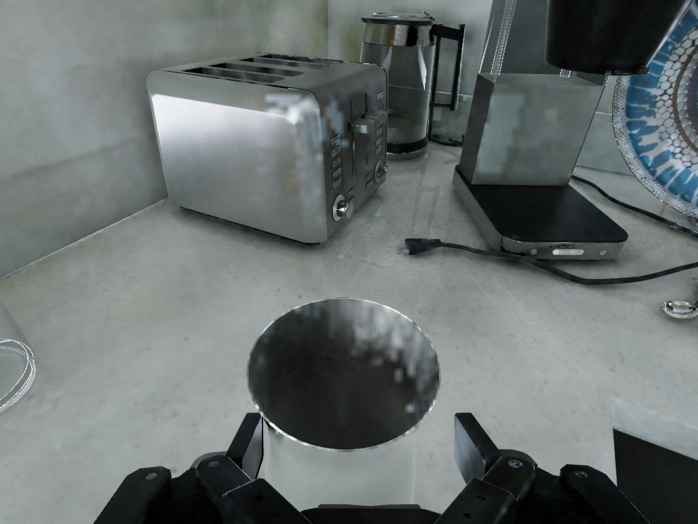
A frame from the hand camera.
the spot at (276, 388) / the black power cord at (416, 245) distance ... 14.2 inches
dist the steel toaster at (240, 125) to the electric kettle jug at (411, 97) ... 16.5 inches
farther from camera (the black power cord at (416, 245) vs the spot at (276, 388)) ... the black power cord at (416, 245)
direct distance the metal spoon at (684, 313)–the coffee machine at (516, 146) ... 12.1 inches
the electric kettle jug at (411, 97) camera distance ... 29.9 inches
